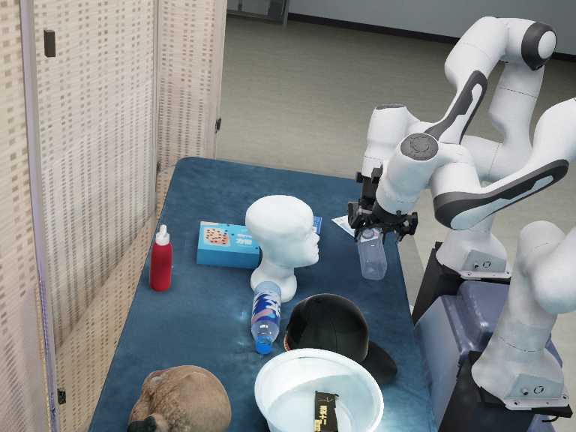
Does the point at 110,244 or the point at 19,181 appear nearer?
the point at 19,181

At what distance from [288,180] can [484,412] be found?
3.507ft

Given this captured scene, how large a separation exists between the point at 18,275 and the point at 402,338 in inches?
38.57

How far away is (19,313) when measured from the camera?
1032 mm

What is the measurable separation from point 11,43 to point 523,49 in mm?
1247

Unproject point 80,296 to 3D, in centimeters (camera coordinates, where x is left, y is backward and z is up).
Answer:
(57.9, -185.6, -22.5)

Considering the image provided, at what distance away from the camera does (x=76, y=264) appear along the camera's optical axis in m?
1.784

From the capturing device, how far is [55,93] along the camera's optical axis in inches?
58.77

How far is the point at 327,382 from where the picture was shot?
1.442 metres

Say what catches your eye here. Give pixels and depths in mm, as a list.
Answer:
- clear water bottle (376, 264): 1524 mm
- red bottle (163, 256): 1620 mm
- small black box (322, 400): 1407 mm
- light blue cookie box (214, 245): 1799 mm

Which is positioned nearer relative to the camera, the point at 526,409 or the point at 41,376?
the point at 41,376

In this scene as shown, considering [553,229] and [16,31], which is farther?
[553,229]

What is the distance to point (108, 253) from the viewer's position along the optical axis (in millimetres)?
1913

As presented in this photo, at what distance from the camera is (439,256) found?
1.980m

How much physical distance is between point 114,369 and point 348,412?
509 millimetres

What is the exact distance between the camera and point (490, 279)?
6.328 feet

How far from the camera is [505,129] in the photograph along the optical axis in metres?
1.767

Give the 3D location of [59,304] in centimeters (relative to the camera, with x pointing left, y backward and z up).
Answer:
(61.0, -177.6, -23.6)
